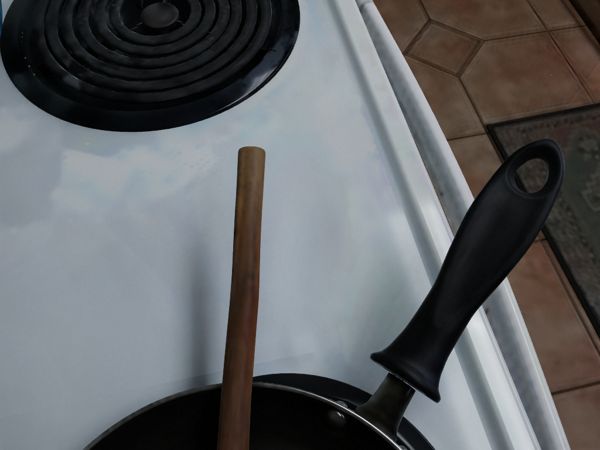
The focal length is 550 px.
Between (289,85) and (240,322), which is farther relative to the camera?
(289,85)

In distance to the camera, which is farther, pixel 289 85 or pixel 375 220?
pixel 289 85

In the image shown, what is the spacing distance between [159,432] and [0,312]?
13.6 cm

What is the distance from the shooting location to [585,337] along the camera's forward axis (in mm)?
1256

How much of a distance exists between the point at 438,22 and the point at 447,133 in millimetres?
461

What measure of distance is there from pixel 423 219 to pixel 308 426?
15.4 centimetres

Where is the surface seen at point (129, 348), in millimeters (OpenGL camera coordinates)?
(-100, -72, -323)

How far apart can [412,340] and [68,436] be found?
19.2cm

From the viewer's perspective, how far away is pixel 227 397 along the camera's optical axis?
0.827ft

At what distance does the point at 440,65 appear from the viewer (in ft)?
5.536

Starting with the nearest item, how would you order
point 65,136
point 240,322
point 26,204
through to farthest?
point 240,322 → point 26,204 → point 65,136

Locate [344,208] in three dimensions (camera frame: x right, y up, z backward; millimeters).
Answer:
(30, 11, -373)

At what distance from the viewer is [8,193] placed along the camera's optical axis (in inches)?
14.86

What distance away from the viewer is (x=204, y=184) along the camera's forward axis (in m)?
0.382

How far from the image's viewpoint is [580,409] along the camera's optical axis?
1176 mm

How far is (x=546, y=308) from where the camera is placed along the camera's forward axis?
1.291 meters

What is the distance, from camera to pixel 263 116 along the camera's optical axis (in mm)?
413
